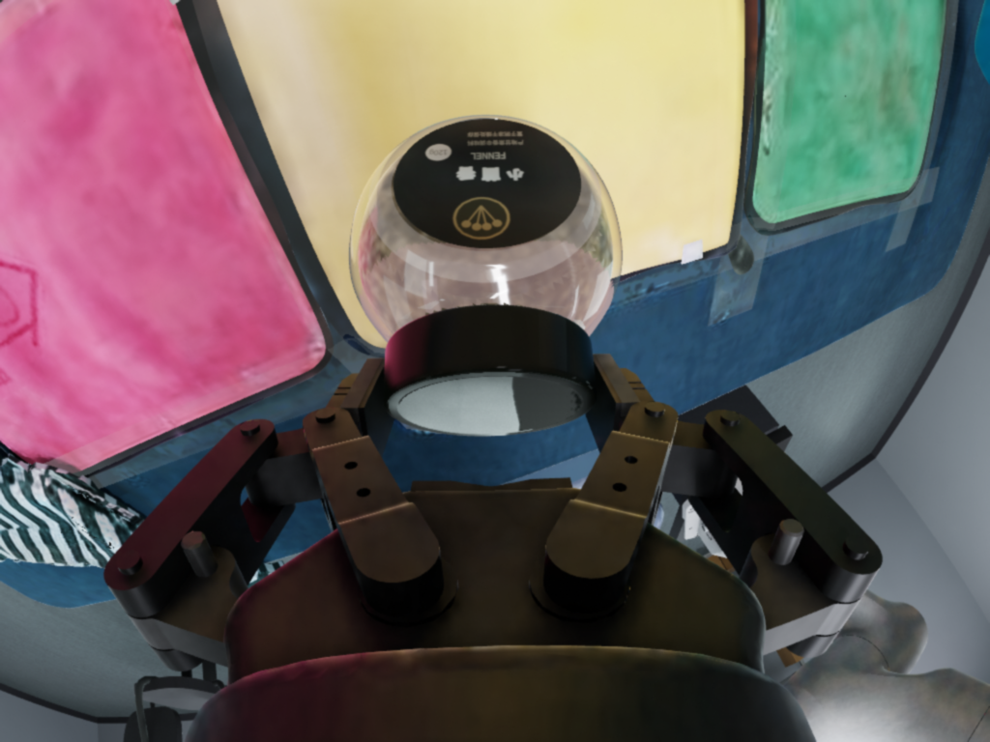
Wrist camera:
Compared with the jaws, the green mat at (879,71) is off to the right.
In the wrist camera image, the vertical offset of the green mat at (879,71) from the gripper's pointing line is 18.9 centimeters up.
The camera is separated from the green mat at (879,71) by 24.5 centimeters.
